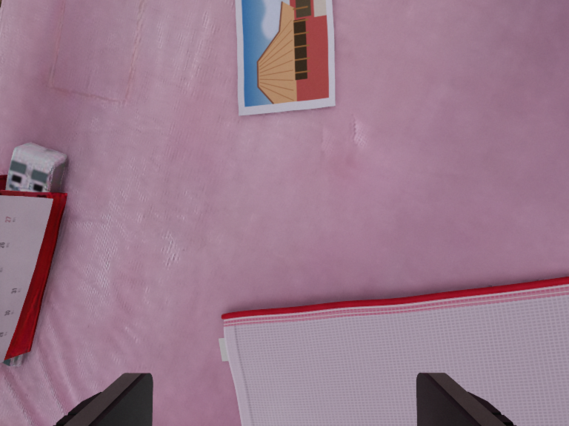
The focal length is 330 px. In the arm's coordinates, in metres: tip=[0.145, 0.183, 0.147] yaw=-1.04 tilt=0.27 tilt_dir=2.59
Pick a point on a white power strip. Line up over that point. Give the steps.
White power strip: pixel (30, 167)
Where the gripper would land: (341, 255)
Error right in the image ≈ -0.343 m
Error up in the image ≈ 0.088 m
Image right, in the arm's axes = (cos(yaw), sin(yaw)) = (cos(-1.04), sin(-1.04)) = (0.506, -0.862)
Image up, in the arm's axes = (-sin(yaw), cos(yaw)) = (0.862, 0.506)
Move = error right × image right + error up × image up = -0.343 × (0.506, -0.862) + 0.088 × (0.862, 0.506) = (-0.098, 0.340) m
New position = tip + move = (0.145, 0.183) + (-0.098, 0.340) = (0.047, 0.523) m
Distance to move = √((-0.098)² + 0.340²) = 0.354 m
Lined up before moving (within 0.02 m)? 0.354 ≥ 0.02, so no
